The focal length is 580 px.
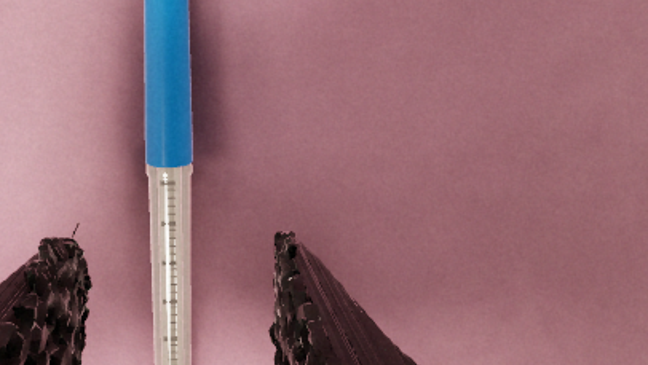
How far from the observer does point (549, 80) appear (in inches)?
4.86

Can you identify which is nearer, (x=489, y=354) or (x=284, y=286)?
(x=284, y=286)

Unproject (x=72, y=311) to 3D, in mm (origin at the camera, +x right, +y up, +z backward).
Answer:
(-39, -20, -87)

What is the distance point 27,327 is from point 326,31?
0.075 meters

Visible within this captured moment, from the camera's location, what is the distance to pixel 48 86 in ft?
0.341

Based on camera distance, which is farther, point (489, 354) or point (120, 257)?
point (489, 354)

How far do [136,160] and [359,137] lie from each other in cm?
4.5

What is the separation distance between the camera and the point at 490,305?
0.436ft

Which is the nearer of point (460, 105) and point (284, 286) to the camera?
point (284, 286)

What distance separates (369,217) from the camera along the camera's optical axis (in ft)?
0.404

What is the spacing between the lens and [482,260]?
13.0 centimetres

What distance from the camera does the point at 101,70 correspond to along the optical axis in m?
0.105

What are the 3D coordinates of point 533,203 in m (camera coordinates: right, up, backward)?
(0.042, -0.004, -0.129)

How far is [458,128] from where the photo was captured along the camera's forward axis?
0.401 feet

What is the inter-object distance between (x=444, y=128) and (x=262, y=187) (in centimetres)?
3.8

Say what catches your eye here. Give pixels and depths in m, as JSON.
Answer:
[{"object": "stick thermometer", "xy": [169, 281], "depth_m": 0.110}]

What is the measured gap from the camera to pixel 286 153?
11.6cm

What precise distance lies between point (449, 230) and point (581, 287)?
0.032 m
